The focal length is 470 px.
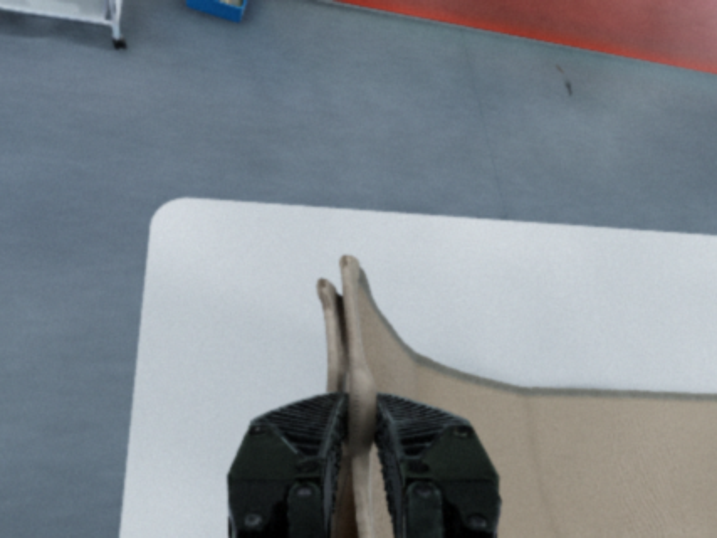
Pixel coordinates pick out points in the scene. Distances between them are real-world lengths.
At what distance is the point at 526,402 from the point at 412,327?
5.90 inches

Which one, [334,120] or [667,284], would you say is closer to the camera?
[667,284]

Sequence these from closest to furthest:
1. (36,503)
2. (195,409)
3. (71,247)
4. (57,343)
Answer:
(195,409) < (36,503) < (57,343) < (71,247)

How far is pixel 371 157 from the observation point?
1.680 metres

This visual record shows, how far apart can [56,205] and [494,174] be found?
57.45 inches

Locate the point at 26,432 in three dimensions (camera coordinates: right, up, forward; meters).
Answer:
(-0.747, -0.368, 1.052)

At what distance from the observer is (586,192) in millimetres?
1910

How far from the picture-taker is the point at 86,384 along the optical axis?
3.697 ft

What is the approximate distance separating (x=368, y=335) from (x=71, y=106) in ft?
5.104

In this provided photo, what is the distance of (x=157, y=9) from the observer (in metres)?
1.701

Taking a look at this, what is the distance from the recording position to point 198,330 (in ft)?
1.535

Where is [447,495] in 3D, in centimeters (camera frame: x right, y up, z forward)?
(2.1, -5.4, 11.4)

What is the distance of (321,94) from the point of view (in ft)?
5.715

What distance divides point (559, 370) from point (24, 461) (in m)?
1.119

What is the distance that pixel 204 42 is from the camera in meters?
1.693

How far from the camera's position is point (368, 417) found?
178 millimetres

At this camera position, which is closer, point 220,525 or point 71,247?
point 220,525
